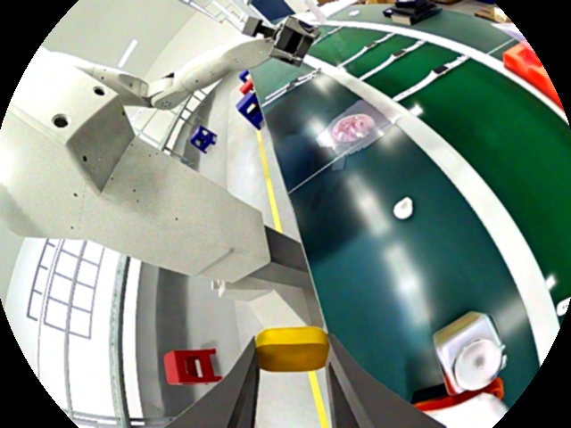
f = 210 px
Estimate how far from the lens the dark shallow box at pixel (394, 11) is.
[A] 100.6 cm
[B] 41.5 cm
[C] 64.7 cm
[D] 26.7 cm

[B]

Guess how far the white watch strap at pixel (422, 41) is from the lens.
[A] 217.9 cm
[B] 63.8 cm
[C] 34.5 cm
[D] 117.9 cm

[C]

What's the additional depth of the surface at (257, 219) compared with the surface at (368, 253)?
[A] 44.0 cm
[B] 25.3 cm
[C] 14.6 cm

[B]

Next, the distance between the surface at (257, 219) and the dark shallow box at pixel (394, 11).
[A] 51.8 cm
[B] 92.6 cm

[B]

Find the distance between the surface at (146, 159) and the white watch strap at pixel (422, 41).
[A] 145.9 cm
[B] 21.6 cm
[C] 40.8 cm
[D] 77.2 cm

[D]

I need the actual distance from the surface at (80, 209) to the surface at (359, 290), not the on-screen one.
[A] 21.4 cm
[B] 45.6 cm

[B]

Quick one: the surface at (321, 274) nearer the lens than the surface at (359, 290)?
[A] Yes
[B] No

[B]

